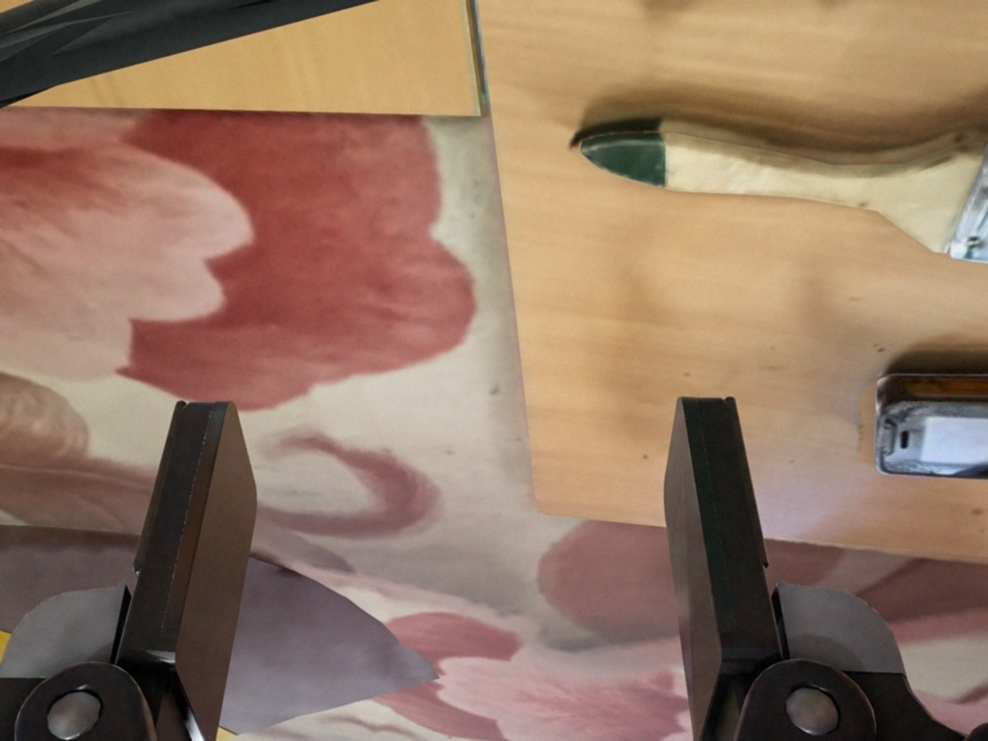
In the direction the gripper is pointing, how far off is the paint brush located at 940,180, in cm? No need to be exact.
around 19 centimetres
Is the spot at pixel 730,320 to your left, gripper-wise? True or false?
false
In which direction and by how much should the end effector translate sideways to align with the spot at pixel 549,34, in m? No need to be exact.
right: 0.02 metres
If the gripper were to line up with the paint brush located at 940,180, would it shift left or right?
right
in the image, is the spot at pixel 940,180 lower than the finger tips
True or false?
false
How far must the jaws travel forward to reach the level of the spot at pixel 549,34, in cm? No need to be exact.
around 22 centimetres
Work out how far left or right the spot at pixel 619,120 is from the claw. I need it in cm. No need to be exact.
right: 5 centimetres
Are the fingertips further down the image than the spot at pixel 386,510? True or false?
false
